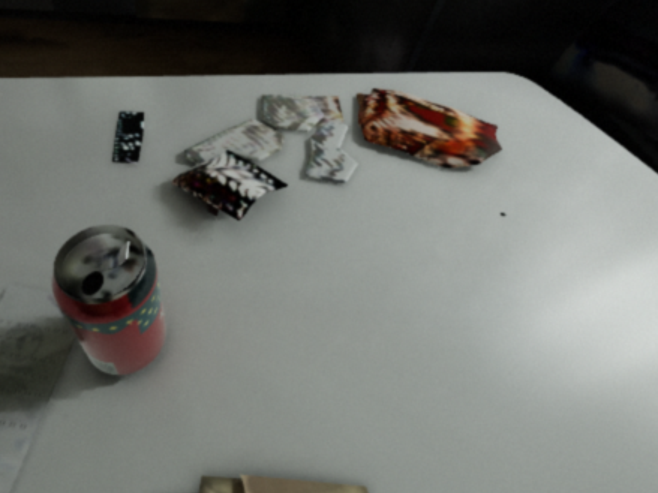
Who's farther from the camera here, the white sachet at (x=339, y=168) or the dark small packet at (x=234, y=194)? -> The white sachet.
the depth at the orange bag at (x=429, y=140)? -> Roughly 55.3 cm.
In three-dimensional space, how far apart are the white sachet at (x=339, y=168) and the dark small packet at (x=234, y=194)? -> Roughly 16.1 cm.
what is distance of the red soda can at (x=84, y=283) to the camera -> Roughly 19.4 cm.
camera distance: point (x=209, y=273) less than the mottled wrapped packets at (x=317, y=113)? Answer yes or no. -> Yes.
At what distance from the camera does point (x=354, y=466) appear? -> Roughly 30.6 cm.
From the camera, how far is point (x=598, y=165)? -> Roughly 64.3 cm.
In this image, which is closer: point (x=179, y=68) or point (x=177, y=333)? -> Point (x=177, y=333).
